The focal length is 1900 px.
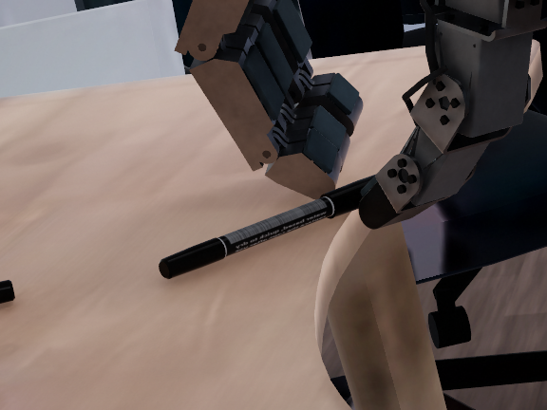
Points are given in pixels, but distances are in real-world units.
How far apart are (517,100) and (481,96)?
23 mm

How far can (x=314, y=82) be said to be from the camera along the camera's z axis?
0.924m

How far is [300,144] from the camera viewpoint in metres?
0.863

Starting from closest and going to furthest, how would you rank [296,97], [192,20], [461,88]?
[461,88], [192,20], [296,97]

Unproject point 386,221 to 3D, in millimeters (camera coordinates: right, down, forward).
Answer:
(49, 7, 822)

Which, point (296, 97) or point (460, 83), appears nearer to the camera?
point (460, 83)

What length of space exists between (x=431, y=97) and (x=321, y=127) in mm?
123

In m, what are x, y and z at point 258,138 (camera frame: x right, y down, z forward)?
(-0.007, -0.030, 0.854)

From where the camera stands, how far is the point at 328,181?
0.861m

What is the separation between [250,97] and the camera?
84.4cm

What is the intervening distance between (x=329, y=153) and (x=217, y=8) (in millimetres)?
91

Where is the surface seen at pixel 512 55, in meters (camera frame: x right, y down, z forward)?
(0.097, -0.060, 0.768)

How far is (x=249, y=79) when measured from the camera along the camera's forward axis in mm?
842

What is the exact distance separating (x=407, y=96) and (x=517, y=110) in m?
0.046

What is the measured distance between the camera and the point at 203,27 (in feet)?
2.724

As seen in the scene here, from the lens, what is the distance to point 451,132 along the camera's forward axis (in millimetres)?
769

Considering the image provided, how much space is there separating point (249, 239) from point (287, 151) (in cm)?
6.9

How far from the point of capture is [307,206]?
82.8 centimetres

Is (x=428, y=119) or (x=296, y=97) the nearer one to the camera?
(x=428, y=119)

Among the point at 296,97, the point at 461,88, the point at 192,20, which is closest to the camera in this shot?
the point at 461,88

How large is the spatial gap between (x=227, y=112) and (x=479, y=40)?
143 mm

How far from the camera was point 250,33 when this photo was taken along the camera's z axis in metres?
0.869

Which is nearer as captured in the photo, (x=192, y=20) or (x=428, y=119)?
(x=428, y=119)
